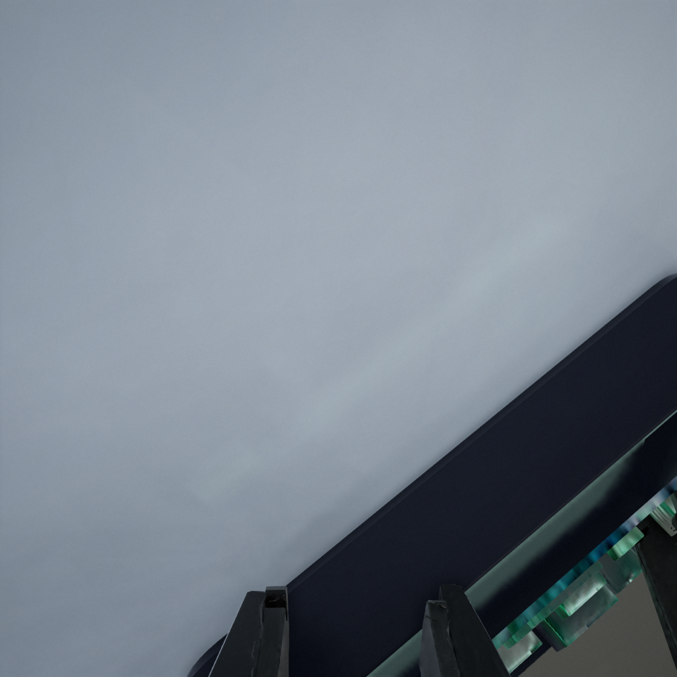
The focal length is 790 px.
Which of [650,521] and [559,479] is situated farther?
[650,521]

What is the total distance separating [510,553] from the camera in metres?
0.112

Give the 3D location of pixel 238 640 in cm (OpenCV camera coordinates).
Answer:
(-1.2, 3.6, 9.3)

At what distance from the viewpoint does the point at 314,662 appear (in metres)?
0.109

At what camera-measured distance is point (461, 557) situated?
0.369 feet

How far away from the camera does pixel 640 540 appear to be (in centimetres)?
19.0

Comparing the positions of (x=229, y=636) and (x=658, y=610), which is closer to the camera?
(x=229, y=636)

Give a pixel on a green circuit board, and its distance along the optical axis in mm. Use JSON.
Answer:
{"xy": [557, 609], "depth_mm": 186}

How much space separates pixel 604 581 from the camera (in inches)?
7.23

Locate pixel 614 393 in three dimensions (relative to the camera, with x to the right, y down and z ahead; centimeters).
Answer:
(4.2, 0.8, 12.0)

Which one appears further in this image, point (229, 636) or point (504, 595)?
point (504, 595)

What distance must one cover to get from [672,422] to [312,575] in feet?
0.323

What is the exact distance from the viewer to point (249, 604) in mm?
100

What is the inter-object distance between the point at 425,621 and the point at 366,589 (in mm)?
15

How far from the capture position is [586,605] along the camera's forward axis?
0.634 feet

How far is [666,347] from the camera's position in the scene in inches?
4.82

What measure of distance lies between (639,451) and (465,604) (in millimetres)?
113
